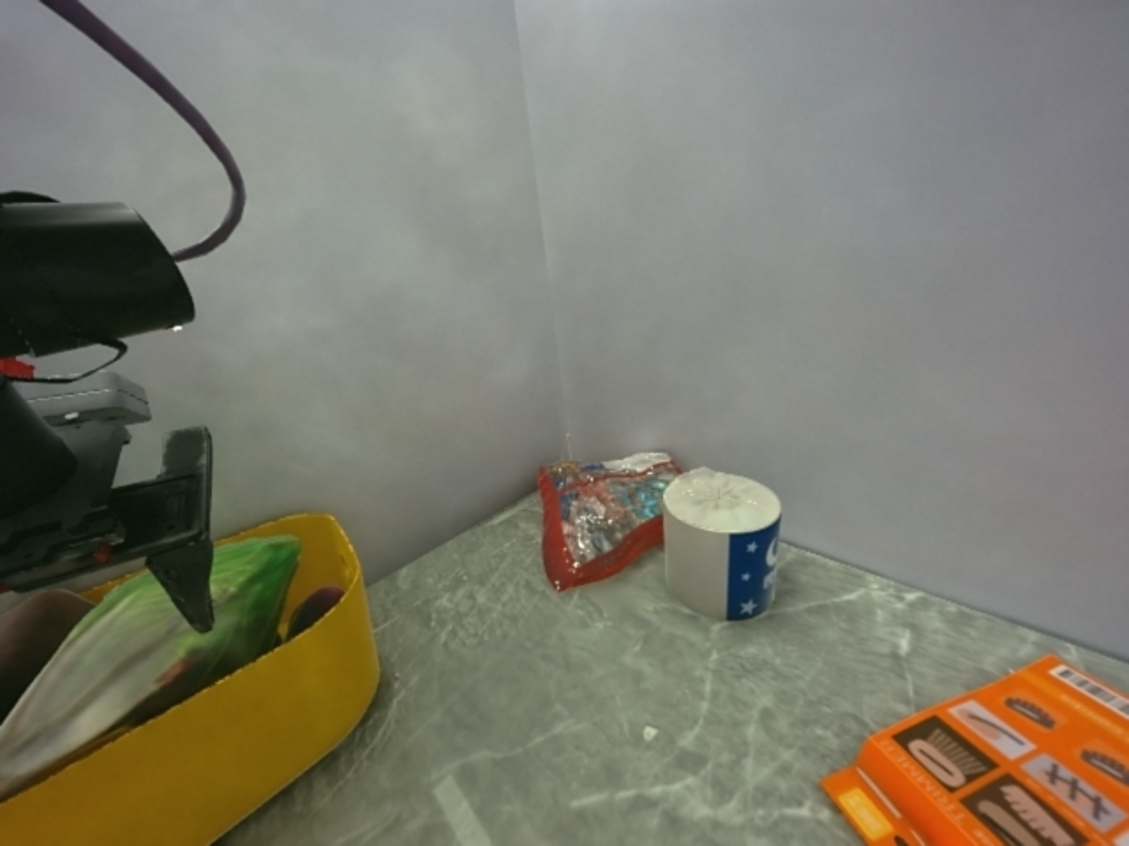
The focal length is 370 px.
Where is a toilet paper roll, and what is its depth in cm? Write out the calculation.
Location: (704, 510)
Endpoints: (722, 472), (722, 619)
Apparent span = 619 - 472 = 147 px
Physical span ~ 14.1 cm
Depth = focal length * physical span / apparent span = 370 * 14.1 / 147 = 35.5 cm
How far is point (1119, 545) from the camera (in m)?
0.272
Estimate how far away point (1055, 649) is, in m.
0.291
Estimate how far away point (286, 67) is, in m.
0.350
